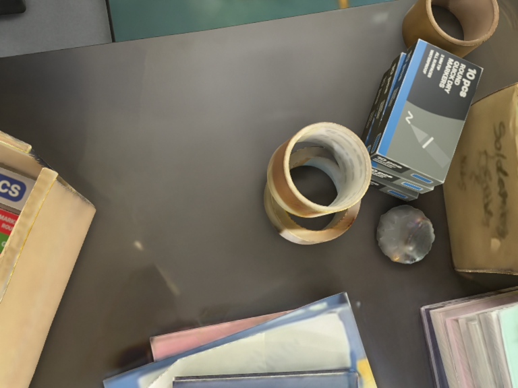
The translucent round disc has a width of 6.5 centimetres.
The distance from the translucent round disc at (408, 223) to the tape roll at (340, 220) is 8.9 centimetres.
